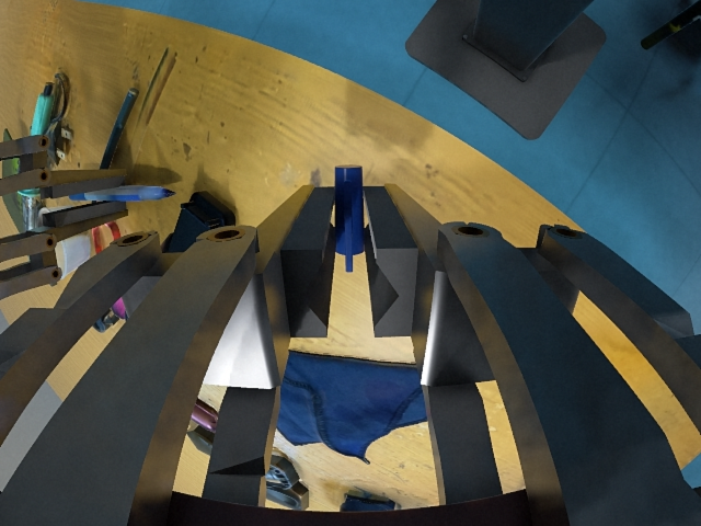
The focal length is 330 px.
Which is at less depth: the blue cylinder at <349, 184> or the soldering iron at <47, 106>?

the blue cylinder

which one closer to camera, the blue marker pen at <113, 195> or the surface at <540, 250>?

the surface at <540, 250>

what is distance of the surface at <299, 225> to the camera
Report lengths in cm.

7.1 centimeters

Is the surface at <3, 251> in excess of 24 centimeters from the lens? Return a boolean.

false

